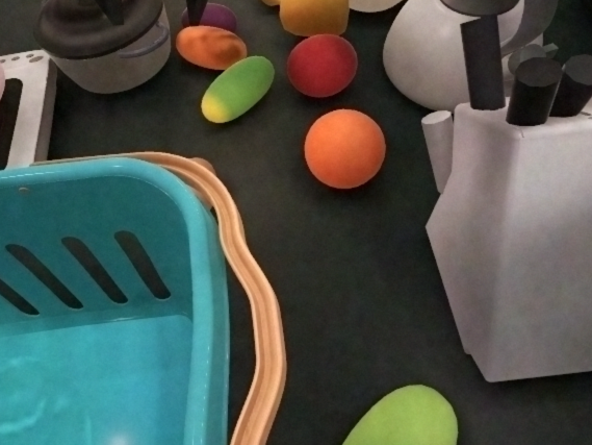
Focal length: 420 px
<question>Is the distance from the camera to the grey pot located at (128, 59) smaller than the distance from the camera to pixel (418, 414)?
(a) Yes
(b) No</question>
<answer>b</answer>
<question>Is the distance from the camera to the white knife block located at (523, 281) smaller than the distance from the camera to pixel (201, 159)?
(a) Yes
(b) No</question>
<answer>a</answer>
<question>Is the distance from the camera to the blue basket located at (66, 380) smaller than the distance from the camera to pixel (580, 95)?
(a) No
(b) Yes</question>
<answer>a</answer>
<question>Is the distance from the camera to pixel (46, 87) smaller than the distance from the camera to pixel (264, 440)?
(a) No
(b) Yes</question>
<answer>a</answer>
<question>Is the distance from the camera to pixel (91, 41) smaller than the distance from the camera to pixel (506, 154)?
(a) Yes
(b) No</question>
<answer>b</answer>
